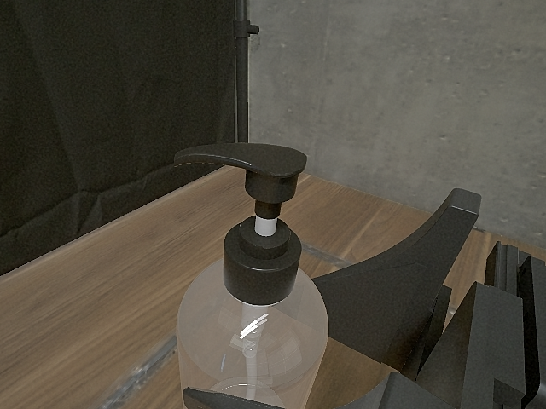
Prompt: Work out how far the spot at pixel [511, 123] is from the camera's viewpoint. (Unit: inches) Roughly is fine.
Response: 19

Prompt: Need to know how much deeper the spot at pixel [324, 183] is than the spot at pixel [47, 144]. (Unit: inches) Roughly is fine.
Response: 10

Prompt: Depth of the spot at pixel [409, 175] from the viewer, in inches? Roughly is fine.
Response: 23

Prompt: What's the depth of the spot at pixel [133, 95] in this frame, in inches? Roughly is fine.
Response: 20

